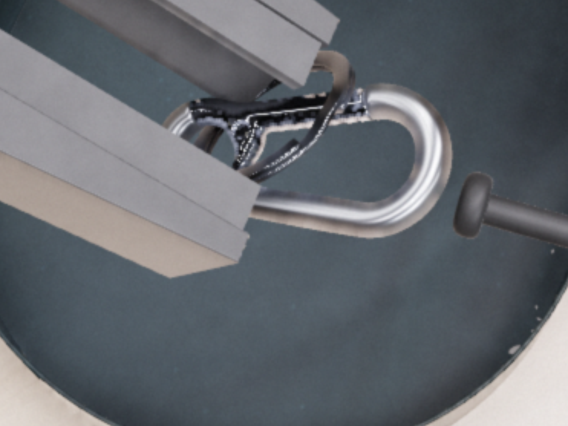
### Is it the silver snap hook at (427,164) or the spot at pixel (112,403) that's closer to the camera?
The silver snap hook at (427,164)

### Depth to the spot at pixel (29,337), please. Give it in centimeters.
~46.5 centimetres

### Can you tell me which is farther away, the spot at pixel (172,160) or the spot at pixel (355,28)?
The spot at pixel (355,28)

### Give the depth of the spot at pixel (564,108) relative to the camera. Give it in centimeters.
~47.6 centimetres

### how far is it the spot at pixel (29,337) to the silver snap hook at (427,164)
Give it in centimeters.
~20.9 centimetres

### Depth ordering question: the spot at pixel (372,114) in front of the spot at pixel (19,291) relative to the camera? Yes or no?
Yes

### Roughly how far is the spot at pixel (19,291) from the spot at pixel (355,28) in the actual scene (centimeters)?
~10.8 centimetres

